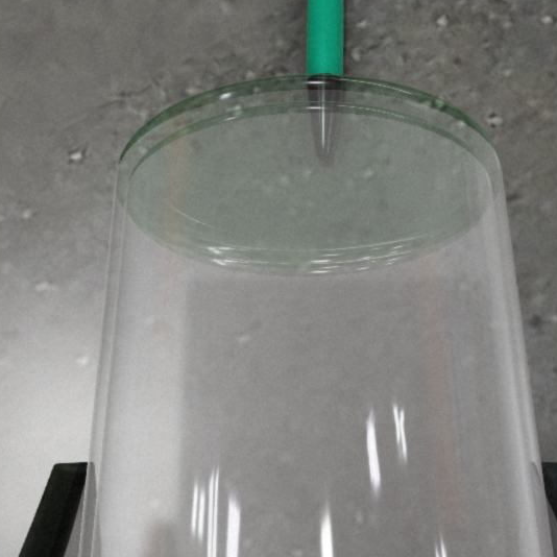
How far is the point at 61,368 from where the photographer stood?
23.9 centimetres

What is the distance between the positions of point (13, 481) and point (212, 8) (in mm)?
141

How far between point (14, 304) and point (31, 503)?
51 millimetres

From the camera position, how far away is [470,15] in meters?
0.273

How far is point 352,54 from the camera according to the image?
26.8 centimetres

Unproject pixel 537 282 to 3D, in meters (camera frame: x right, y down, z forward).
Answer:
(0.068, 0.001, 0.249)

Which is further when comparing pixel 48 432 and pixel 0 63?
pixel 0 63

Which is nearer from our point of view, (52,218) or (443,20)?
(52,218)

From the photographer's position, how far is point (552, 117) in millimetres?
263

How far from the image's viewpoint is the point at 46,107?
0.855 ft

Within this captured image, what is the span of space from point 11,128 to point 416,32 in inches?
4.59

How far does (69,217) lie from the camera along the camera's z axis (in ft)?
0.824

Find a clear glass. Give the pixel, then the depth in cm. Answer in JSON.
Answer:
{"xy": [298, 453], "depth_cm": 13.3}

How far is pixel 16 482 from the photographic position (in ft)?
0.755

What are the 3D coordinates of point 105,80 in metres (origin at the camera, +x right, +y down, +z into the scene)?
(-0.048, -0.055, 0.264)

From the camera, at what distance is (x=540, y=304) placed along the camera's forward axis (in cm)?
24.7
